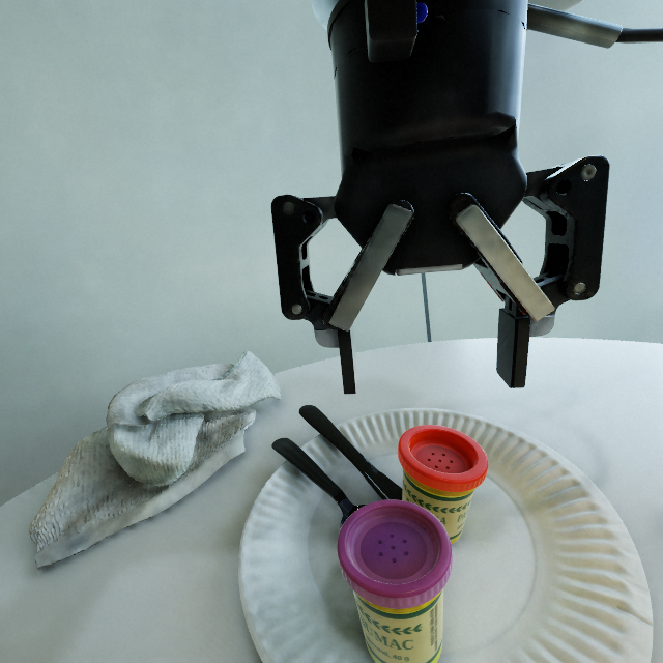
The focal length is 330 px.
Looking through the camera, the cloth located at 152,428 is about 31.7 centimetres away.
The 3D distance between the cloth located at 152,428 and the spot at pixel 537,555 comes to 31.6 centimetres.
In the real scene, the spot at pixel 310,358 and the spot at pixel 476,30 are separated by 68.2 centimetres, point to point.
